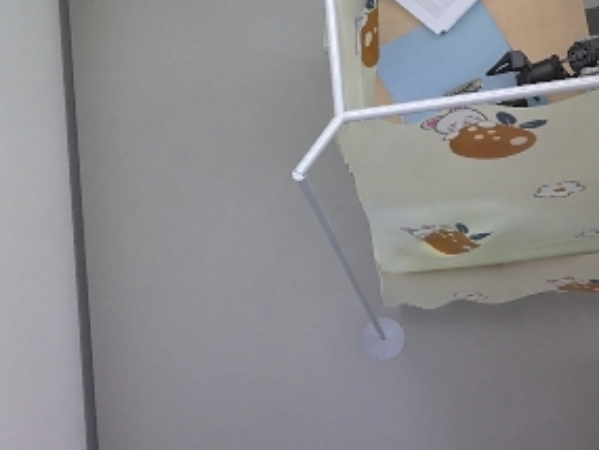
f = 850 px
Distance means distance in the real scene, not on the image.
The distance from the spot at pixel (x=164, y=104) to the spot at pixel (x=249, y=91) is 33 cm.
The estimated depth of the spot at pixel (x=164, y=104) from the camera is 323 cm.
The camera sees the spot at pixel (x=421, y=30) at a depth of 231 cm.
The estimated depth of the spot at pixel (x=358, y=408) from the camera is 279 cm.
